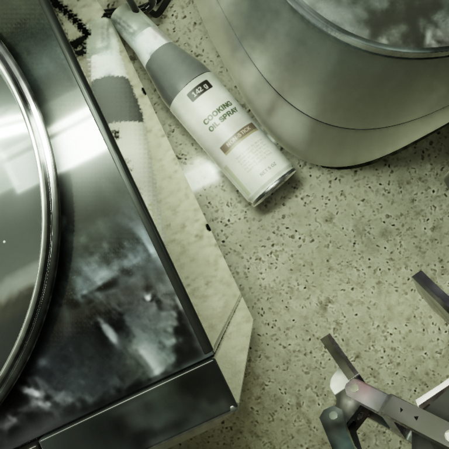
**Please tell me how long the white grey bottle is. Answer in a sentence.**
The real-world length of the white grey bottle comes to approximately 8.9 in.

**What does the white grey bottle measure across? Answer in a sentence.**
The estimated width of the white grey bottle is 2.1 in.

